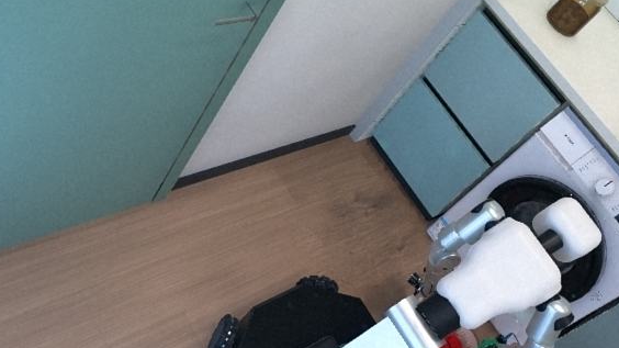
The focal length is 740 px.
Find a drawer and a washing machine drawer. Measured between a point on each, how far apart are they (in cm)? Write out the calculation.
Drawer: pixel (495, 110), depth ≈ 272.0 cm
Washing machine drawer: pixel (555, 132), depth ≈ 255.4 cm
Difference in the image plane ≈ 17.7 cm
Depth difference = 272.0 - 255.4 = 16.6 cm
Straight-line distance = sqrt(difference in the image plane^2 + depth difference^2) = sqrt(17.7^2 + 16.6^2) = 24.3 cm
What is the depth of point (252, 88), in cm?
236.5
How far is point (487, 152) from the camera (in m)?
2.784
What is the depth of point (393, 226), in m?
3.038
